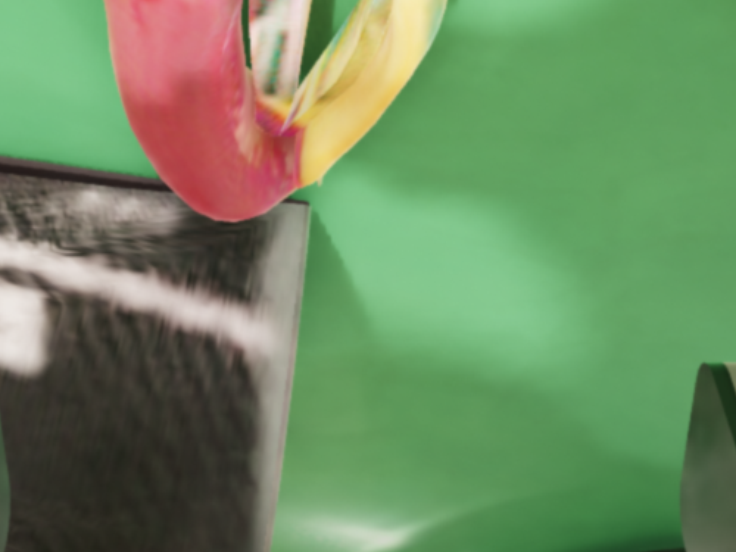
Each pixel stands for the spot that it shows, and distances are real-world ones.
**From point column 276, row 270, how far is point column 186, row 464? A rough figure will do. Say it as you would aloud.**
Four centimetres.

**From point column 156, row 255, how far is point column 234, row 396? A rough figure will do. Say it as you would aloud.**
Three centimetres.

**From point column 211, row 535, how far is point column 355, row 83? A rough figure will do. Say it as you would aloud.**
Seven centimetres.

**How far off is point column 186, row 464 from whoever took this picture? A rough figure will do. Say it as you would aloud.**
Twenty-five centimetres.

